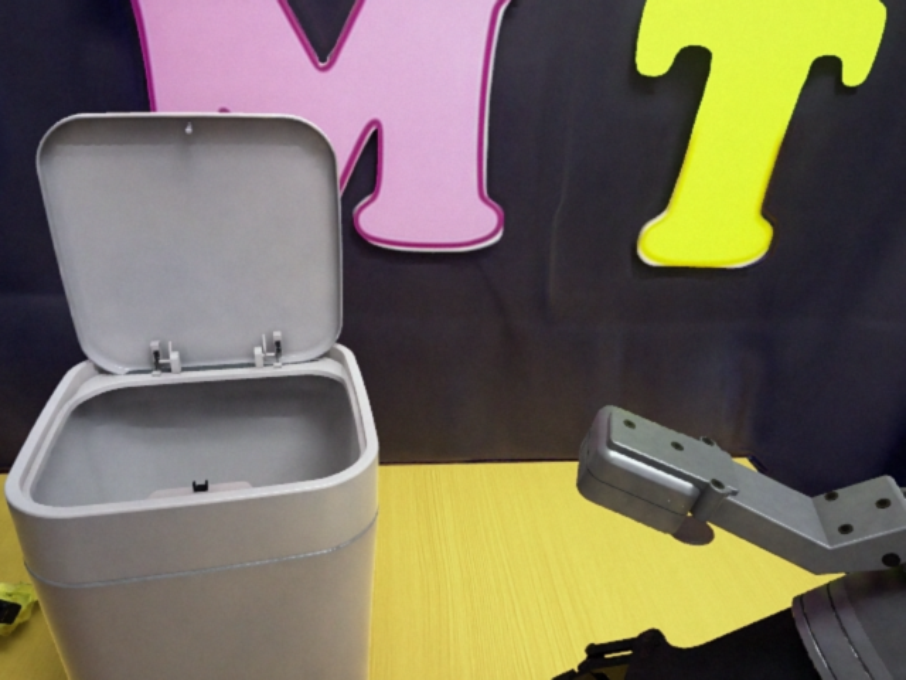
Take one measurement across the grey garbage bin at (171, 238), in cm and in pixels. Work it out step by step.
True span ≈ 22.3 cm
Opposite edges: (50, 395), (366, 395)
Span in the image = 366 - 50 = 316 px
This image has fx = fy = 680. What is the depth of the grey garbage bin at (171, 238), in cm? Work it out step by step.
Distance from the camera = focal length · true span / span in the image = 680 · 22.3 / 316 = 48.0 cm
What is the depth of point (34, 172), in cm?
65.5
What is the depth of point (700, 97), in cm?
70.8
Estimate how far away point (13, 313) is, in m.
0.731
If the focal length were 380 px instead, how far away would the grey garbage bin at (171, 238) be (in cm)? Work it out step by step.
Distance from the camera = focal length · true span / span in the image = 380 · 22.3 / 316 = 26.8 cm
